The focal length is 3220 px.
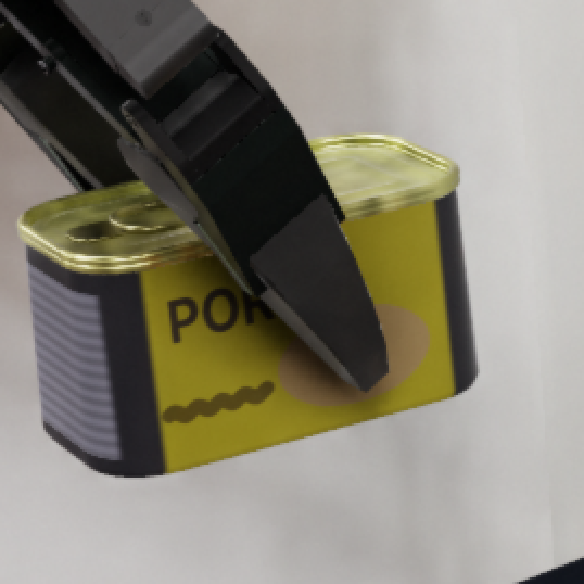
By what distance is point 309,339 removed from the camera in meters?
0.71

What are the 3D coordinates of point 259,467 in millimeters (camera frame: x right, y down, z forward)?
(-16, 87, 1598)

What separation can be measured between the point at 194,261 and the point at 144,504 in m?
1.02

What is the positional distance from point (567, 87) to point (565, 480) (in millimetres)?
174

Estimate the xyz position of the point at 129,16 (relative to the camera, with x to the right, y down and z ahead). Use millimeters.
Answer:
(-32, -55, 641)

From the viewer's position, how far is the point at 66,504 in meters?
1.79

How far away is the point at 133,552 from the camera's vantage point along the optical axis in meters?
1.73

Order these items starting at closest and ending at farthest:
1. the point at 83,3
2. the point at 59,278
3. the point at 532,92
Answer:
the point at 83,3 → the point at 59,278 → the point at 532,92

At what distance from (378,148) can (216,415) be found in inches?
3.50

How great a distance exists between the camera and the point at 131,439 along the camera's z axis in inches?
27.82

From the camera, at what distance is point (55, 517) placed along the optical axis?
1802 millimetres

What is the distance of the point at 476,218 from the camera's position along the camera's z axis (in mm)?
1387

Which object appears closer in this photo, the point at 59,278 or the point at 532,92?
the point at 59,278

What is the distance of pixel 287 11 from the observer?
1471 mm

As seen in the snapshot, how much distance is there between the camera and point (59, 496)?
1.79 metres

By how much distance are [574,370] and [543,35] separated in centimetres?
14.9

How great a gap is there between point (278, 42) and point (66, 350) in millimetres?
781

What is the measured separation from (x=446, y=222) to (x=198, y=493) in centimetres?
94.1

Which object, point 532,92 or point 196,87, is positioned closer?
point 196,87

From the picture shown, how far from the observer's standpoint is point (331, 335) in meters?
0.69

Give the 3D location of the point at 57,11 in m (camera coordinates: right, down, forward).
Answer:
(-0.049, -0.059, 0.674)

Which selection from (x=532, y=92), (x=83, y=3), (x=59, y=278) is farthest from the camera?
(x=532, y=92)
